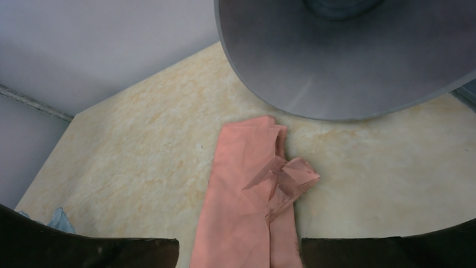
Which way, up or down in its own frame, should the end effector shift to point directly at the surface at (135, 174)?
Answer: Down
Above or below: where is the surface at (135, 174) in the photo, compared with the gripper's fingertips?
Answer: Above
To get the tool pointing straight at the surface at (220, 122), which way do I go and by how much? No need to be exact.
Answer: Left by 4 centimeters, up by 6 centimeters
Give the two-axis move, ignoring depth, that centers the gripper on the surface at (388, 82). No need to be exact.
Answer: Right by 19 centimeters, up by 11 centimeters
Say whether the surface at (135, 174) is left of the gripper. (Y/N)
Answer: Y
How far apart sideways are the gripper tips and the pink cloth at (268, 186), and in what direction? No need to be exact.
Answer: Right by 4 centimeters
